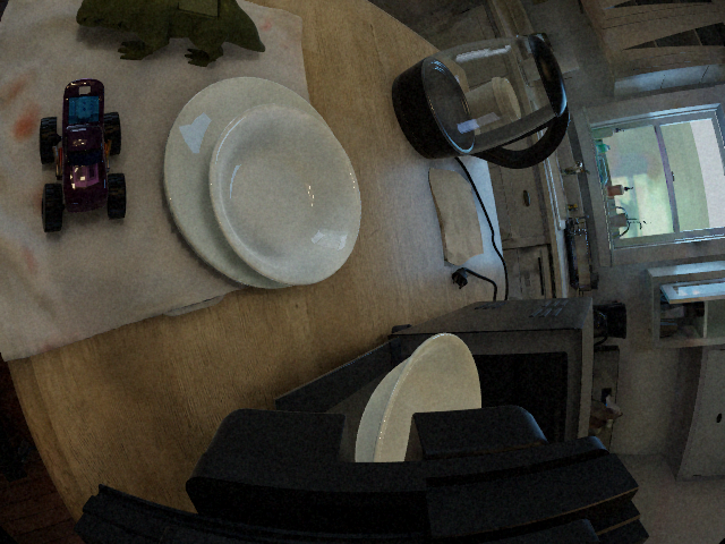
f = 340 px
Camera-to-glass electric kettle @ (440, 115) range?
15.1 inches
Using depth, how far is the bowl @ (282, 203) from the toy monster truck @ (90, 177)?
6.0 inches
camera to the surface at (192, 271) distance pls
8.3 inches
